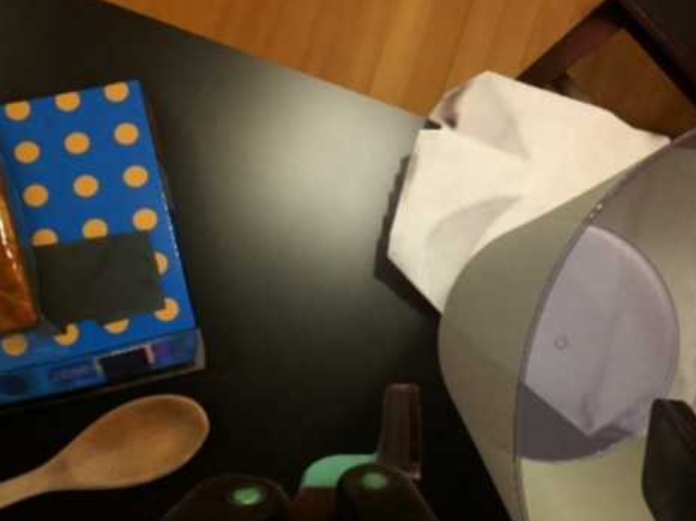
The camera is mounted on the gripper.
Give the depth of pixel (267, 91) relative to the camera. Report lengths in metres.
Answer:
Around 0.527 m
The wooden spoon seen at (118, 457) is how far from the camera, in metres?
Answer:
Around 0.496 m
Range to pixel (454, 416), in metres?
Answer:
Around 0.525 m
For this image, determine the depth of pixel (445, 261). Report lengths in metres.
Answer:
Around 0.503 m
